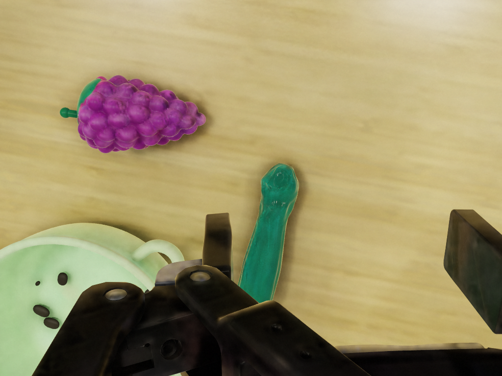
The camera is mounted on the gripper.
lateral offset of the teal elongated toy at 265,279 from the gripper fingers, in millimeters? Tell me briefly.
From here, 13 mm left.

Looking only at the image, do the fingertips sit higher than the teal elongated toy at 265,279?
Yes.

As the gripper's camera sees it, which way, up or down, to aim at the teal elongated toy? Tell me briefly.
I'd say down.

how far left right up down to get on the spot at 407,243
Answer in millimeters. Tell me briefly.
Approximately 83 mm right and 84 mm down.

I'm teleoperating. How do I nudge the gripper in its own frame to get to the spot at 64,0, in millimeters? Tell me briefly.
Should be 140 mm left, 69 mm up and 201 mm forward.

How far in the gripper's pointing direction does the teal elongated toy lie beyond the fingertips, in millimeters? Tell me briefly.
Approximately 140 mm.

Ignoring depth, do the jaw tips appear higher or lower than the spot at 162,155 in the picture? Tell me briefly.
The jaw tips are lower in the picture.

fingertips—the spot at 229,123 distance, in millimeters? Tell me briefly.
Looks like 180 mm.

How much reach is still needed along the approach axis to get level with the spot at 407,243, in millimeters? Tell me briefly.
It's 149 mm.

